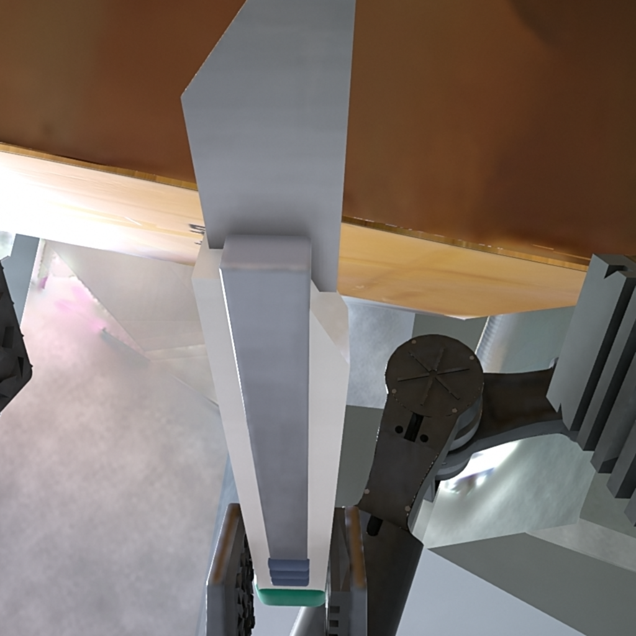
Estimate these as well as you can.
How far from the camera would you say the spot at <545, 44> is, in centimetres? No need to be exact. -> 56 centimetres
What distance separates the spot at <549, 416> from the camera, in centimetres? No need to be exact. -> 39 centimetres
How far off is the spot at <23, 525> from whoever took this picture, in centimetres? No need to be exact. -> 121 centimetres
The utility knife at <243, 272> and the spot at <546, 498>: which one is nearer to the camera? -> the utility knife at <243, 272>
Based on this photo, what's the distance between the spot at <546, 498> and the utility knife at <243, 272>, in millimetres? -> 1747 millimetres
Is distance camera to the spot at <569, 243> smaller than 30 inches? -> yep
